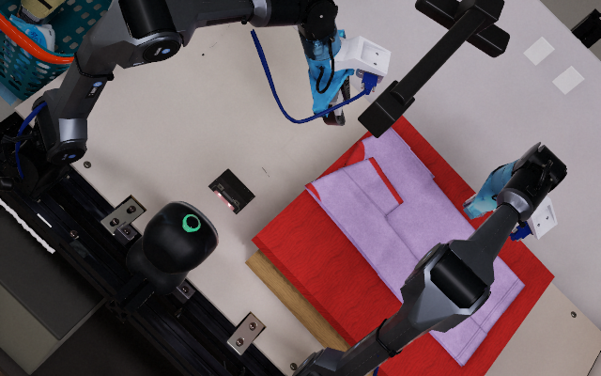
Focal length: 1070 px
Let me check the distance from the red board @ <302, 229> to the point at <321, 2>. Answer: 0.42 m
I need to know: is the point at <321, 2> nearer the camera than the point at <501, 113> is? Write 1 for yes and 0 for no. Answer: 1
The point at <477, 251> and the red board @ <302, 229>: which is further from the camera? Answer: The red board @ <302, 229>
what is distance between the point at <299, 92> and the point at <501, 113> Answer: 0.39 m
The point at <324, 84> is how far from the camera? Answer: 1.66 m
